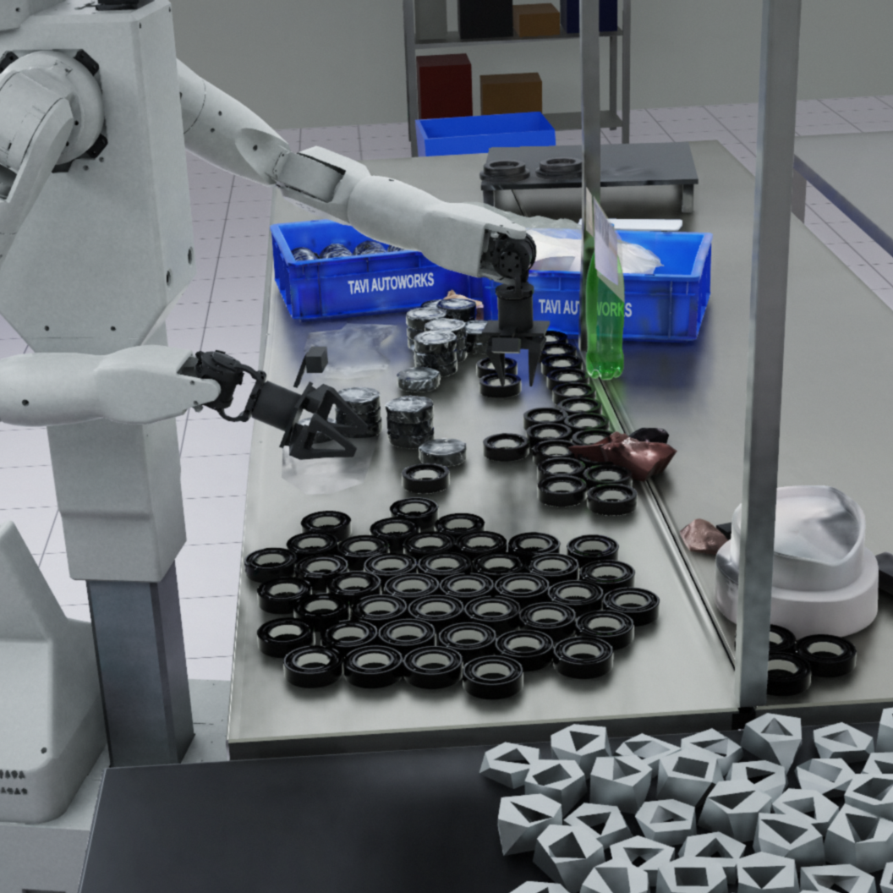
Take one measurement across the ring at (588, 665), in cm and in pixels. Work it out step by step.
Physical size ≈ 7.2 cm
Opposite edges: (553, 657), (612, 657)
Apparent size = 612 − 553 = 59 px
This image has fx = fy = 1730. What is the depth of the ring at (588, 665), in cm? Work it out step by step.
Depth = focal length × physical size / apparent size = 1730 × 7.2 / 59 = 211.1 cm
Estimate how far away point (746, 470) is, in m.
1.901
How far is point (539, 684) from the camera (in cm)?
208.4
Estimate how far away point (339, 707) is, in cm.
205.9
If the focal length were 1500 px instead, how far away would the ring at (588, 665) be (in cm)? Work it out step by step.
Depth = focal length × physical size / apparent size = 1500 × 7.2 / 59 = 183.1 cm
